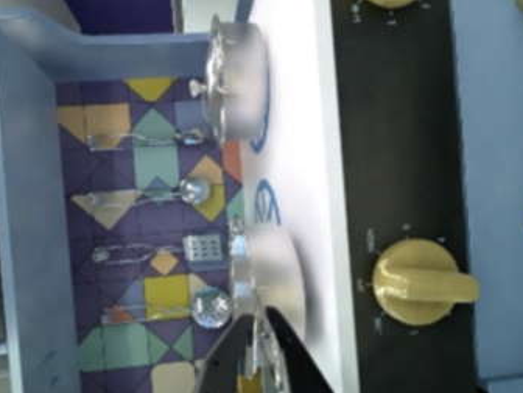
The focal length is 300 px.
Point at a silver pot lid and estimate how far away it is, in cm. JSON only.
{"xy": [215, 117], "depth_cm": 23.8}
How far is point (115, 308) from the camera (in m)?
0.343
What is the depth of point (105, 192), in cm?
33.8
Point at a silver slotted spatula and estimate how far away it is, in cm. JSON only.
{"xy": [200, 247], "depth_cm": 34.1}
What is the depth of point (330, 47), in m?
0.137
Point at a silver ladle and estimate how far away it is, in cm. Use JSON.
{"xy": [190, 189], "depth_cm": 34.0}
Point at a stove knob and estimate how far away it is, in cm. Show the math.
Location: (425, 269)
Edges: (386, 250), (448, 312)
Size in the image = sqrt((448 - 386)**2 + (312 - 250)**2) = 88 px
True size ~ 3.9 cm
Depth = focal length * true size / size in the image = 300 * 3.9 / 88 = 13.3 cm
